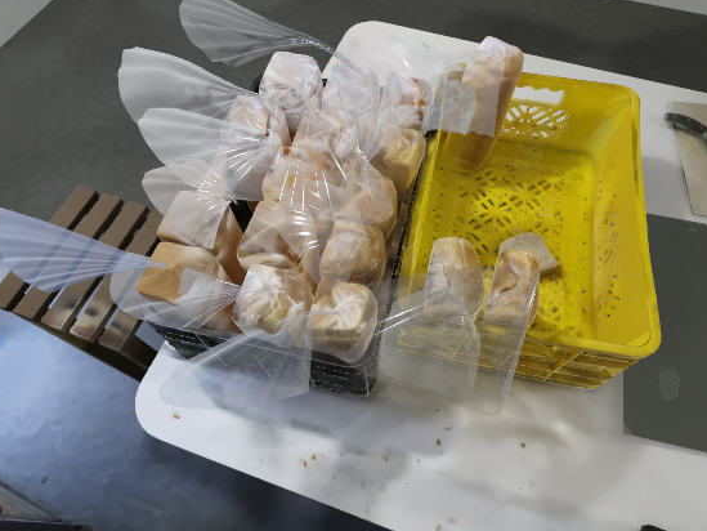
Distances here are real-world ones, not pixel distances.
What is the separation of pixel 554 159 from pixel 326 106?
56.9cm

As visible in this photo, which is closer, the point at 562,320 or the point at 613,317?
the point at 613,317

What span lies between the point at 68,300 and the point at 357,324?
28.10 inches

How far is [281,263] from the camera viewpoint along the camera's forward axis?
65.6 cm

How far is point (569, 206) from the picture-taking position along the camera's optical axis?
0.966 metres

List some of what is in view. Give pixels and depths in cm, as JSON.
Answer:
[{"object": "bagged loaf", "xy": [488, 98], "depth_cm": 81.1}]

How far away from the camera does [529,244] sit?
88.7 cm

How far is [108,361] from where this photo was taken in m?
1.296

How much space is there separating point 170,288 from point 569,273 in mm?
751

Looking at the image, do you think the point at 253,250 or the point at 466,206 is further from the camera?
the point at 466,206

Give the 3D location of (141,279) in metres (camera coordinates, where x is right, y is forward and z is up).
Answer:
(-0.306, 0.641, -0.022)

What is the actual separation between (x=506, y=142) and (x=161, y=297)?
855 mm

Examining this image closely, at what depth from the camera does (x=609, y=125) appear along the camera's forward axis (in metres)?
0.958

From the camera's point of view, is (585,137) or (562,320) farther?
(585,137)

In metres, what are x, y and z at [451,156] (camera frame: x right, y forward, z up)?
(0.226, 1.010, 0.245)

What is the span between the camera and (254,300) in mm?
601

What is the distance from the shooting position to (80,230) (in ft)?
3.456

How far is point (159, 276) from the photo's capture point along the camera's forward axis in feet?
2.054
